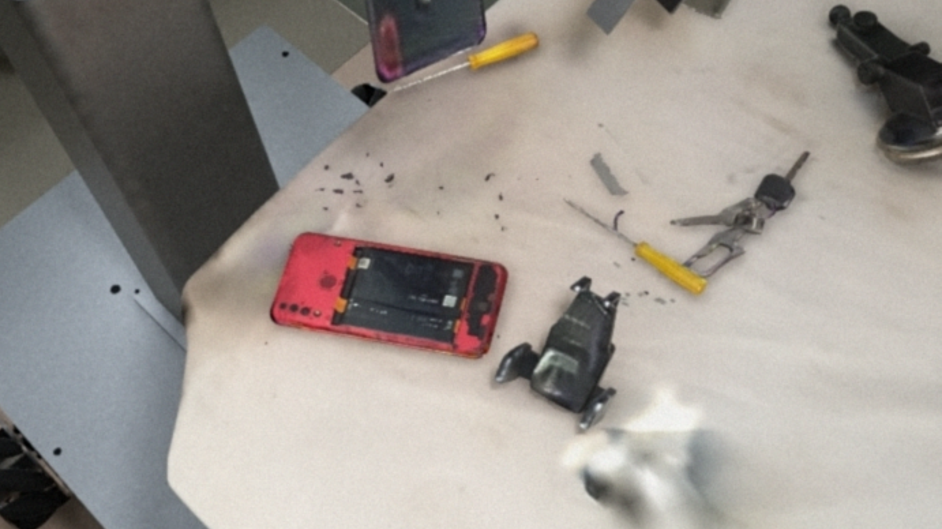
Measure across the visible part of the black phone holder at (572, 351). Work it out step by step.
Actual size ≈ 8.2 cm
Opposite edges: (547, 399), (601, 297)
Size in pixels = √((601 - 547)² + (399 - 297)²) = 115 px
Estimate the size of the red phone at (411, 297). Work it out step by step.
Actual size ≈ 16.6 cm
Opposite edges: (282, 276), (498, 312)
Size in pixels = √((498 - 282)² + (312 - 276)²) = 219 px
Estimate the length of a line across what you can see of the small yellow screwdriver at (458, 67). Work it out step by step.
Actual size ≈ 12.3 cm
Opposite edges: (393, 92), (538, 38)
Size in pixels = √((538 - 393)² + (92 - 38)²) = 155 px
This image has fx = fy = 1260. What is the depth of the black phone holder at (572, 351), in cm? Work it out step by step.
Depth = focal length × actual size / size in pixels = 1260 × 8.2 / 115 = 89.8 cm
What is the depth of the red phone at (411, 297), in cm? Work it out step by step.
Depth = focal length × actual size / size in pixels = 1260 × 16.6 / 219 = 95.5 cm
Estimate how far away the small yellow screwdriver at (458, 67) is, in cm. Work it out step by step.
Depth = focal length × actual size / size in pixels = 1260 × 12.3 / 155 = 100.0 cm
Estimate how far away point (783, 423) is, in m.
0.85
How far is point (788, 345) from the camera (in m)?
0.87
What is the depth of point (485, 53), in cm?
100.5
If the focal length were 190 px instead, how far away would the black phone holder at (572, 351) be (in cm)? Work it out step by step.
Depth = focal length × actual size / size in pixels = 190 × 8.2 / 115 = 13.5 cm
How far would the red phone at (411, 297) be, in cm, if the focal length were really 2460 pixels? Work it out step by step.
Depth = focal length × actual size / size in pixels = 2460 × 16.6 / 219 = 186.5 cm
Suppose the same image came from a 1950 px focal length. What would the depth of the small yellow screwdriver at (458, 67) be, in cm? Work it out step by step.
Depth = focal length × actual size / size in pixels = 1950 × 12.3 / 155 = 154.7 cm
